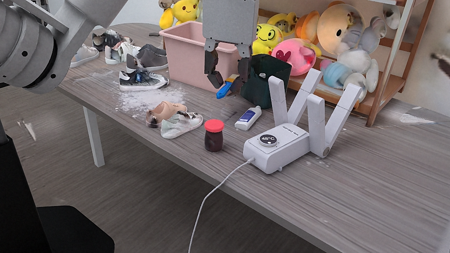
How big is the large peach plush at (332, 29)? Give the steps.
Real span ≈ 17.1 cm
Edges: (323, 48), (345, 4)
Span in pixels = √((345 − 323)² + (48 − 4)²) = 49 px
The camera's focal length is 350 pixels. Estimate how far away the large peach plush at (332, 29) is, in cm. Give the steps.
Depth = focal length × real span / span in pixels = 350 × 17.1 / 49 = 122.1 cm
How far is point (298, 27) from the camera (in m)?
1.42
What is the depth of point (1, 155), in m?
0.92
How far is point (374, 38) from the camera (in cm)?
118.4
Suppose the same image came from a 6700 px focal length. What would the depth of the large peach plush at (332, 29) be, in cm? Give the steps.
Depth = focal length × real span / span in pixels = 6700 × 17.1 / 49 = 2338.2 cm
